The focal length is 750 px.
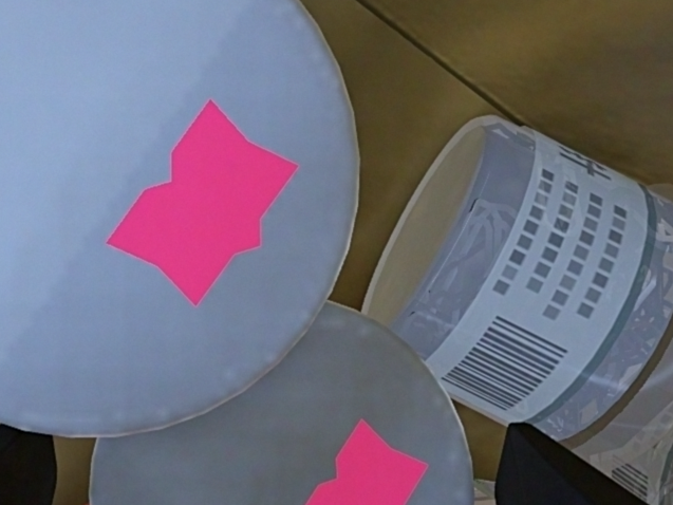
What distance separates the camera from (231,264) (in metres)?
0.08

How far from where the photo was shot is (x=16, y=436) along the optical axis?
0.303 feet

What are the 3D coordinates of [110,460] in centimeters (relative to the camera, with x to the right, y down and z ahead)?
(-3.4, 3.1, 11.0)

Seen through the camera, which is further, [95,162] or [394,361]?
[394,361]

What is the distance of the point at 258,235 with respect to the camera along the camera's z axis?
80 mm

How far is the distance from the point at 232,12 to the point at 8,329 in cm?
4.1

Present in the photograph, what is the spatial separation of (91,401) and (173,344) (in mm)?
11

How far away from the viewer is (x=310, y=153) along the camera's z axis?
8.1 cm

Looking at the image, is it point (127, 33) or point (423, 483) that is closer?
point (127, 33)

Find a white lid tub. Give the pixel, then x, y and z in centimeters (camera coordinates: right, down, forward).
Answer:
(372, 477), at (0.5, 3.3, 11.2)

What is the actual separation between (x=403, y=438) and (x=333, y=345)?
18 millimetres

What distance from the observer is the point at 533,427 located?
10.8 centimetres

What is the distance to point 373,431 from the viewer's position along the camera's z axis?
0.376 feet

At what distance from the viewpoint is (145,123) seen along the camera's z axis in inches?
3.03

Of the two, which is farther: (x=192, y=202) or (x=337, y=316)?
(x=337, y=316)

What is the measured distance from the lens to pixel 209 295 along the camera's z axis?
0.263ft

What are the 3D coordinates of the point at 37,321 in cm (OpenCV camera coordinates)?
(-3.2, 0.7, 7.7)

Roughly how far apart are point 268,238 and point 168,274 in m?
0.01
